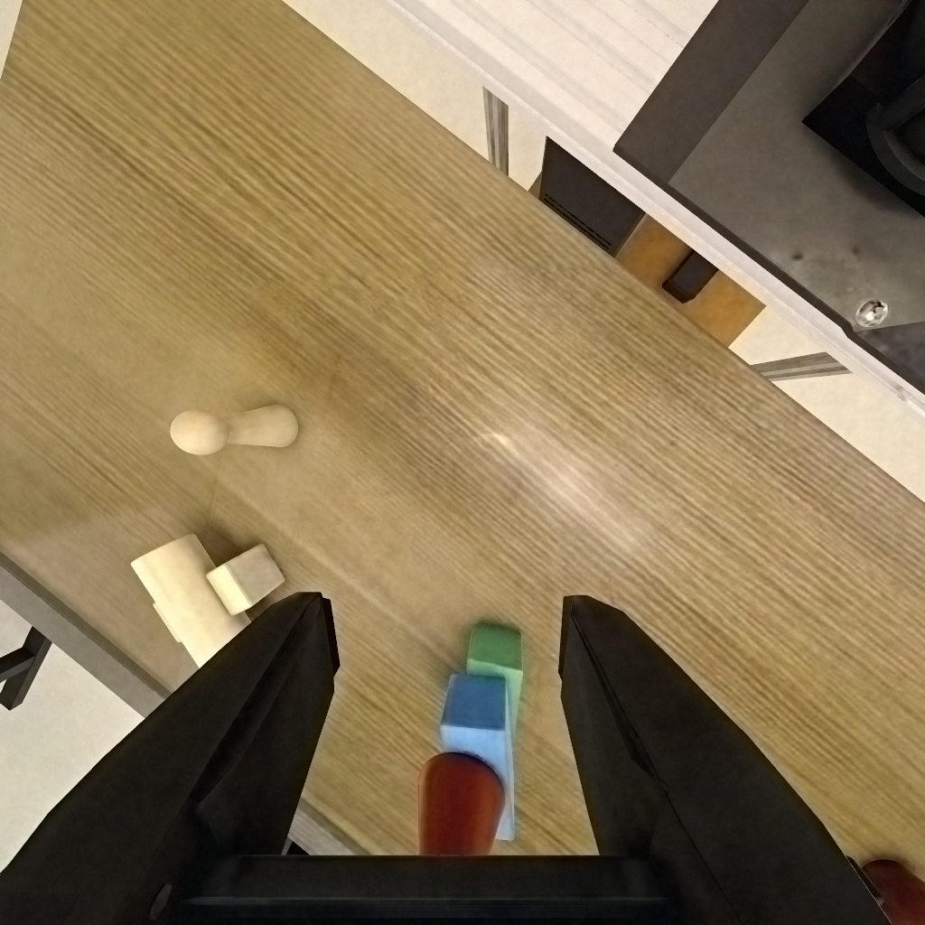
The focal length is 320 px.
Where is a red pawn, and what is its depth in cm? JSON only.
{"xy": [471, 824], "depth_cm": 12.2}
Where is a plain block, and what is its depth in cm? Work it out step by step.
Location: (249, 582)
Edge pixels: (233, 558), (260, 600)
Span in the image = √((260 − 233)² + (600 − 558)²) = 50 px
True span ≈ 2.9 cm
Depth = focal length × true span / span in the image = 320 × 2.9 / 50 = 18.6 cm
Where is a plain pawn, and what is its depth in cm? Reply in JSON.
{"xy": [199, 434], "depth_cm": 13.5}
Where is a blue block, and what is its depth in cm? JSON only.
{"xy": [482, 727], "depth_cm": 13.9}
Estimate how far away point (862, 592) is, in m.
0.16
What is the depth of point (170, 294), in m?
0.19
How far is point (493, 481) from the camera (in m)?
0.18
